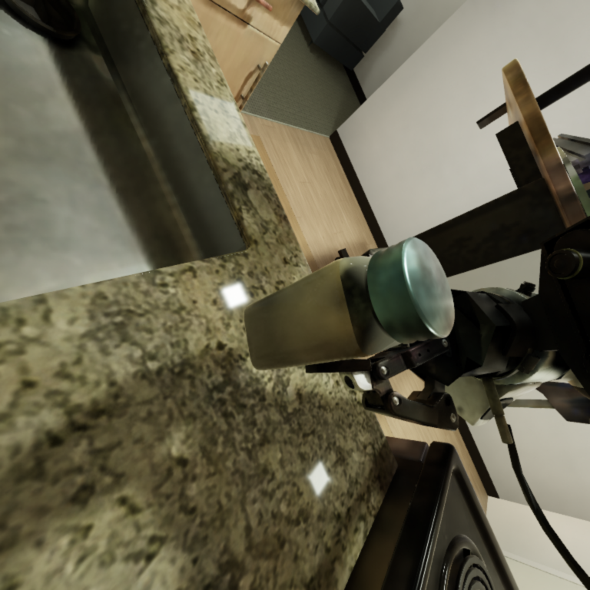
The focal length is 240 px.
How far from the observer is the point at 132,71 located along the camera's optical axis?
379 millimetres

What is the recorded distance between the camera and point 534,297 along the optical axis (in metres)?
0.185

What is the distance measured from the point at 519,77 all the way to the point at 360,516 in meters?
0.641

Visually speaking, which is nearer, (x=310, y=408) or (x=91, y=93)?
(x=310, y=408)

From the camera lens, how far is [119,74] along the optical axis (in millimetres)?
405

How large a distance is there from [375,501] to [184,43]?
68.9 centimetres

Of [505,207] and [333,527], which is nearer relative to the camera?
[333,527]

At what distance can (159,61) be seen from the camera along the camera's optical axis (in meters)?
0.330

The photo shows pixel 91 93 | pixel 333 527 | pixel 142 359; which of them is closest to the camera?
pixel 142 359

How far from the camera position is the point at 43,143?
31.8 centimetres

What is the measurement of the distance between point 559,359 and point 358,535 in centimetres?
29.6

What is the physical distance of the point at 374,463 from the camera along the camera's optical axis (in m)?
0.352

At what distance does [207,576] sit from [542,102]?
89.4 cm

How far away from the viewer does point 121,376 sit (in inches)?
7.60

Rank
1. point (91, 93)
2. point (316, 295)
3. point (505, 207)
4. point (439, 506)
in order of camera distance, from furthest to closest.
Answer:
point (505, 207) → point (91, 93) → point (439, 506) → point (316, 295)

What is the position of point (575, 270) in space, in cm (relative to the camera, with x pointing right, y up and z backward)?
(17.4, 1.6, -15.1)

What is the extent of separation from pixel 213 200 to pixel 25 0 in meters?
0.387

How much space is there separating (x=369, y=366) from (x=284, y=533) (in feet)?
0.718

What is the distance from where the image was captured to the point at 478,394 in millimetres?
225

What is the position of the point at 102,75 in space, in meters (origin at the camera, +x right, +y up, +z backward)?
(-0.313, 0.357, -0.396)

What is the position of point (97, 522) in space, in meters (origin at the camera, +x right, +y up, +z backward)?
(-0.132, -0.153, -0.163)

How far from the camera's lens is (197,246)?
0.408 m

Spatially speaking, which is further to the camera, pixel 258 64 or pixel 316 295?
pixel 258 64
